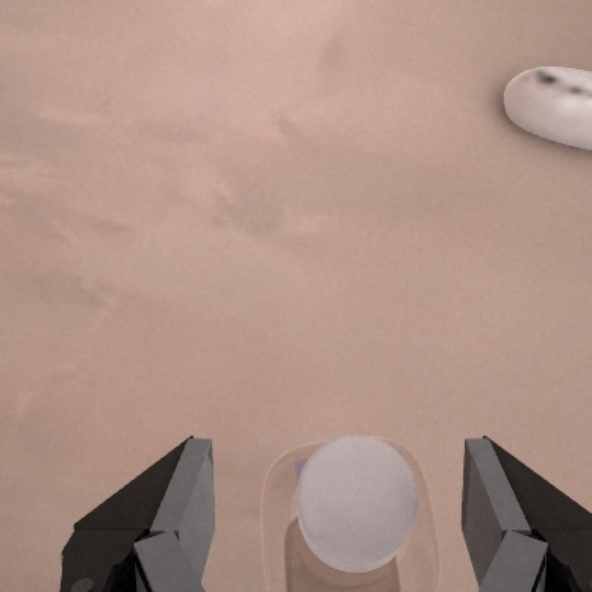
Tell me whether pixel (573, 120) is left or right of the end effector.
Right

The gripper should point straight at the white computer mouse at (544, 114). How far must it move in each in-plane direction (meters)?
Right: 0.164 m, up: 0.088 m

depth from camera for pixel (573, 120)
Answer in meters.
Roughly 0.487 m

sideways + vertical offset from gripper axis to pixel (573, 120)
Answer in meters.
Right: 0.184 m, up: 0.084 m

